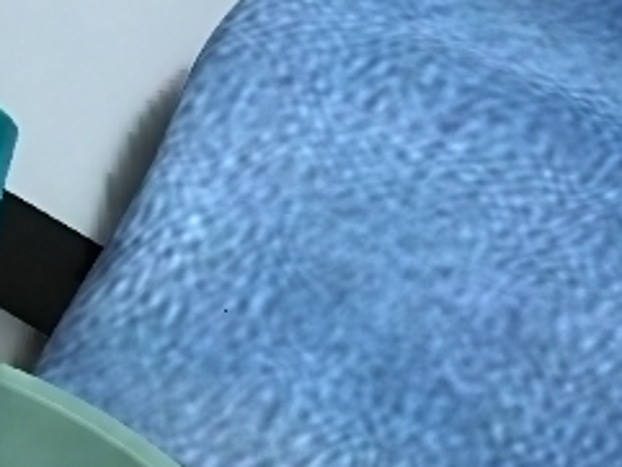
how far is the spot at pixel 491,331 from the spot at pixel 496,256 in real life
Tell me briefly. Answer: Best guess: 12 millimeters.
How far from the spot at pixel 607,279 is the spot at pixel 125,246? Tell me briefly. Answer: Roughly 64 millimeters in a straight line.
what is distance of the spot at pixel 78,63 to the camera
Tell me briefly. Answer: 557 millimeters.
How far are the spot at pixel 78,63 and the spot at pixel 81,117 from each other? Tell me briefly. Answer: Just about 12 millimeters.
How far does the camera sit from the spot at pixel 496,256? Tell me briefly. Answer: Looks like 489 millimeters.
